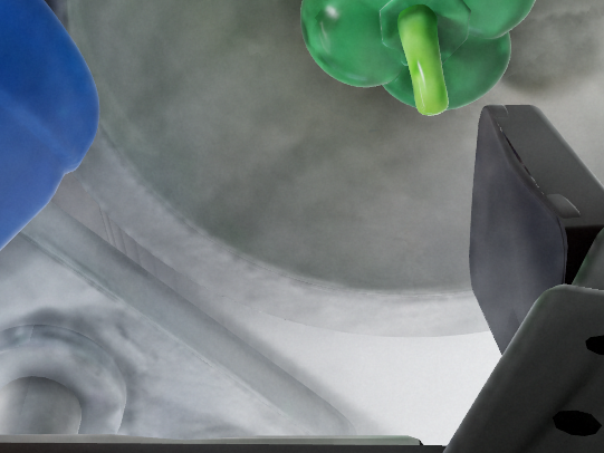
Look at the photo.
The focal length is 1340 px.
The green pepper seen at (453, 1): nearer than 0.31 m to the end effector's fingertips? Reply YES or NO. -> YES
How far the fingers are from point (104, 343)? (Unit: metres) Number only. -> 0.153
